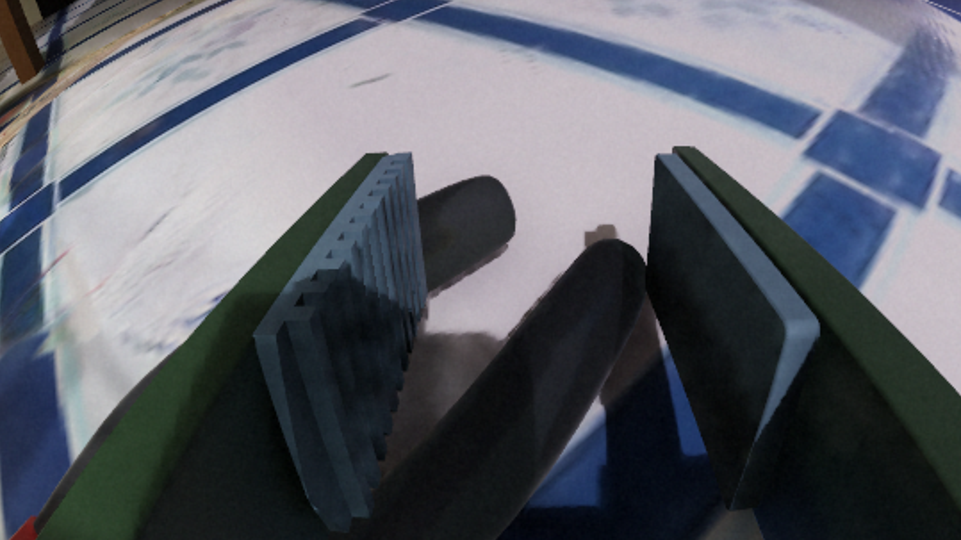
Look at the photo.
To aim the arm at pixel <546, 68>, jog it 1cm right and 1cm up.
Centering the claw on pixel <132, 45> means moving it 31cm left and 3cm up.
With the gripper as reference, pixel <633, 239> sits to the right.
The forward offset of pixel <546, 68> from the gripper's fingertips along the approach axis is 12cm.
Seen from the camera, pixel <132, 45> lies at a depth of 33cm.
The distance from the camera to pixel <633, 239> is 11cm.
